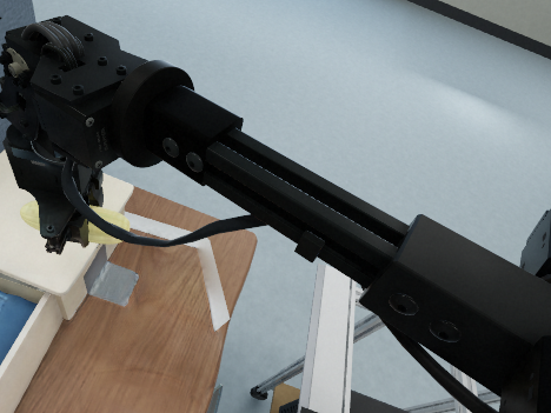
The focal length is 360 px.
Q: Can you tell how far the surface at (x=266, y=194) is from the camera? Reply in plain English.
A: Depth: 5.4 inches.
Q: Depth reading at the surface at (x=420, y=255)? Reply in plain English.
A: 4.8 inches.
Q: Checking: how far is the surface at (x=438, y=260) from my camera right now? Reply in plain English.
A: 4.8 inches from the camera.
Q: Estimate, in the real 3D scene, the distance from the surface at (x=119, y=187) to the surface at (x=311, y=187). Reply in plain English.
A: Roughly 12.6 inches in a straight line.
Q: How far would I have to move to get from the surface at (x=420, y=255) to the surface at (x=13, y=122) in a straight line? Reply in plain English.
A: Looks like 9.1 inches.
Q: Camera distance of the surface at (x=119, y=187)? Reply in plain English.
A: I'd estimate 15.6 inches.
